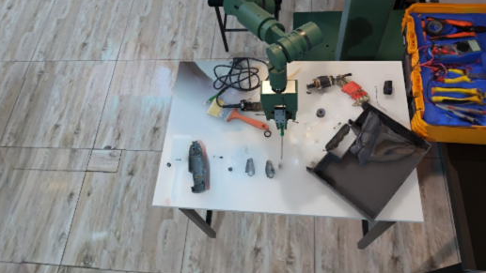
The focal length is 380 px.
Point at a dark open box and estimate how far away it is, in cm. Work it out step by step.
Position in the image: (374, 178)
Edges: (336, 132), (402, 184)
Apparent span = √((402 - 336)² + (184 - 132)²) = 84 px
Physical span ≈ 22.3 cm
Depth = focal length × physical span / apparent span = 380 × 22.3 / 84 = 100.9 cm
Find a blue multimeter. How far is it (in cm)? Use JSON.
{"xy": [444, 56], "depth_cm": 113.9}
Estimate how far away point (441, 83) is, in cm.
113.7
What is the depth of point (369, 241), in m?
1.491
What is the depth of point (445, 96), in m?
1.113
